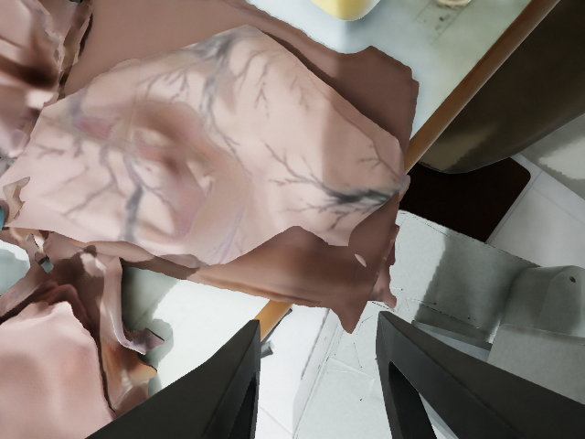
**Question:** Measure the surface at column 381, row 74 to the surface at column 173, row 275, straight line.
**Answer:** approximately 0.166 meters

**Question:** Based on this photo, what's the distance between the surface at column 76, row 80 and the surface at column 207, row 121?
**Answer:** approximately 0.083 meters

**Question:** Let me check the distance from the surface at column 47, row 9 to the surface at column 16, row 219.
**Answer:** approximately 0.117 meters

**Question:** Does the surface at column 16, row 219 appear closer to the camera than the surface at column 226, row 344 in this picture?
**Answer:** no

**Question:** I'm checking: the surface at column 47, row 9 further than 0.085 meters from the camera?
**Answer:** yes

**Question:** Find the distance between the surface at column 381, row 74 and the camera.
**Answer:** approximately 0.222 meters

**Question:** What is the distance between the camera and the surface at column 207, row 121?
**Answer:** approximately 0.215 meters

